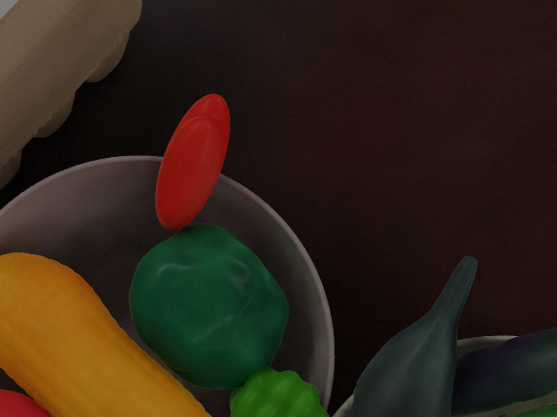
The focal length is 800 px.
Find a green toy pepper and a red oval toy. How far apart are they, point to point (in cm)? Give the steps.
Green toy pepper: pixel (213, 340), depth ≈ 32.1 cm
Red oval toy: pixel (201, 165), depth ≈ 31.4 cm
Offset in the image plane ≈ 6.9 cm
Depth offset = 32.1 - 31.4 = 0.7 cm
Distance = √(offset in the image plane² + depth offset²) = √(6.9² + 0.7²) = 6.9 cm
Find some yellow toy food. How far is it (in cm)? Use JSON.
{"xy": [64, 330], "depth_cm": 32.5}
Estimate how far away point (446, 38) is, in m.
0.41
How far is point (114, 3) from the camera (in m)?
0.38
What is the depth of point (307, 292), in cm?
34.2
